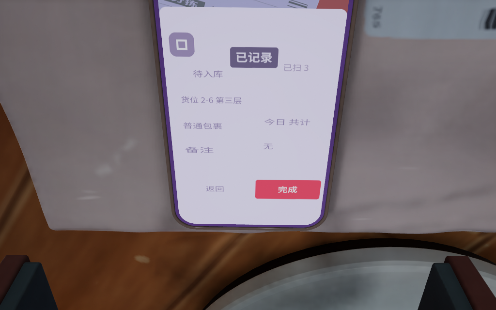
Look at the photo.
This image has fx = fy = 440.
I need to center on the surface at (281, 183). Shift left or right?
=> The surface at (281, 183) lies to the gripper's right.
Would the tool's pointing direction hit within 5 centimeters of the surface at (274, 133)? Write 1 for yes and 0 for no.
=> 1
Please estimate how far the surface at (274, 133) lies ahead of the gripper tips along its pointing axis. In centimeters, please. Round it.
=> Along the tool axis, the surface at (274, 133) sits beyond the tool tip by 9 centimeters.
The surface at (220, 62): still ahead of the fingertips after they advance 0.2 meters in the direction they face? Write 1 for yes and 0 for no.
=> 0
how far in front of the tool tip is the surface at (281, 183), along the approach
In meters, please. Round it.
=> Measured along the approach axis, the fingertips are short of the surface at (281, 183) by 0.09 meters.
